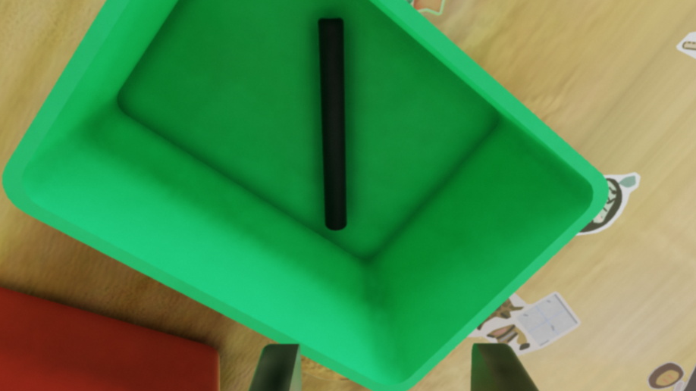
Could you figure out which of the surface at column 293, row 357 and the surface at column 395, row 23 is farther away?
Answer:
The farther one is the surface at column 395, row 23.
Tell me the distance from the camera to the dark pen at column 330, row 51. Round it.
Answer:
Roughly 0.18 m.
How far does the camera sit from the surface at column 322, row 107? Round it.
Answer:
Roughly 0.20 m.
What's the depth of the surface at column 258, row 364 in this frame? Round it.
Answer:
It's 0.09 m away.
